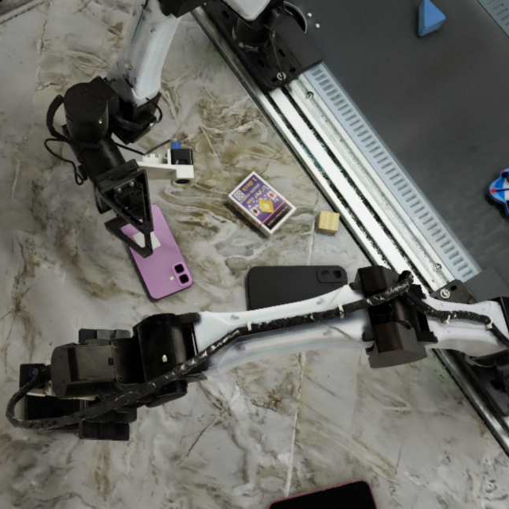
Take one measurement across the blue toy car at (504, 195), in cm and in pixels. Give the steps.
Real size ~ 7.2 cm
Edge pixels: (500, 171), (508, 215)
Size in pixels = sqrt((508 - 500)**2 + (215 - 171)**2) = 45 px
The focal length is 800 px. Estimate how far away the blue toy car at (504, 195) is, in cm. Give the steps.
Distance from the camera = focal length * real size / size in pixels = 800 * 7.2 / 45 = 128.0 cm
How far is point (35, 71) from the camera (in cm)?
133.3
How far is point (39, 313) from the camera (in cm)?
119.8
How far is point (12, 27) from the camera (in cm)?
136.1
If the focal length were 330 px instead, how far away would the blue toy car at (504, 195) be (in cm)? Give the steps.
Distance from the camera = focal length * real size / size in pixels = 330 * 7.2 / 45 = 52.8 cm
